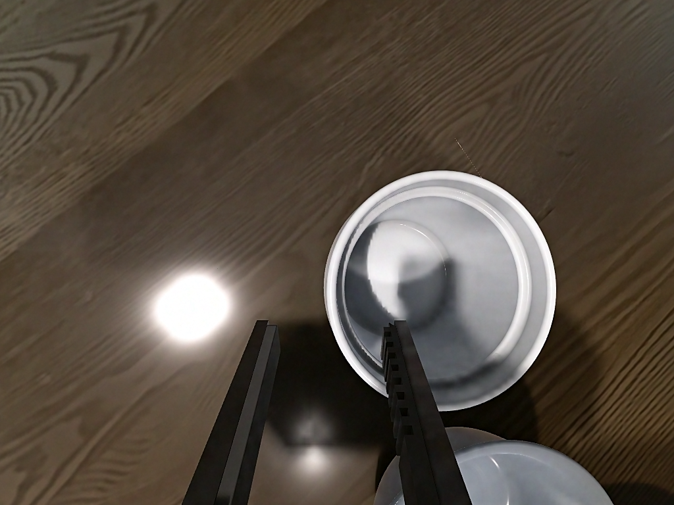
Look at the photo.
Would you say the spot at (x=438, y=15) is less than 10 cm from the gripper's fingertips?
No.

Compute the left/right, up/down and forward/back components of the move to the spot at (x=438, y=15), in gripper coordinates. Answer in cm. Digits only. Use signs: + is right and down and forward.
(6.2, -10.7, 15.1)

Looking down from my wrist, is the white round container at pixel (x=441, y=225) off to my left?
No.

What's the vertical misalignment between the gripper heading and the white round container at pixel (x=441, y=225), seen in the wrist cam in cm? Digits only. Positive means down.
-0.8

